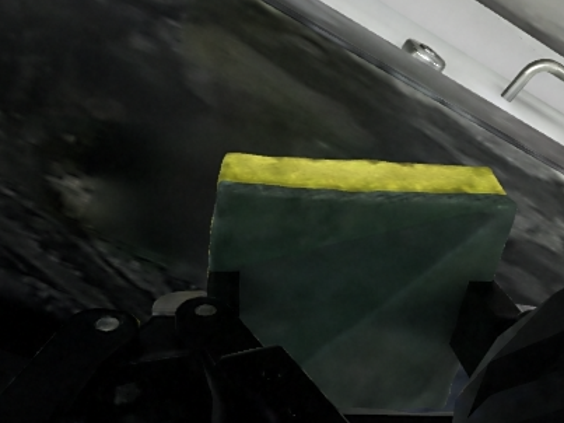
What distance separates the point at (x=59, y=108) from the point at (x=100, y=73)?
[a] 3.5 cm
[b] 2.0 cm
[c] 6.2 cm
b

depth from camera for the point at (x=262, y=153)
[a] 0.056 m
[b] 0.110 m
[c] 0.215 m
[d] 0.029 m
c

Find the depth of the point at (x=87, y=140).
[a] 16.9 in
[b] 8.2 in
b

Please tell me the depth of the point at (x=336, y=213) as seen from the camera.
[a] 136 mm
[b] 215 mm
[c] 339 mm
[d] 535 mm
a

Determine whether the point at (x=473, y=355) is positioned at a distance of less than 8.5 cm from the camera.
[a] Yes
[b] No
b

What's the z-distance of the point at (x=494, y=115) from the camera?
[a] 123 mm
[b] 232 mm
b

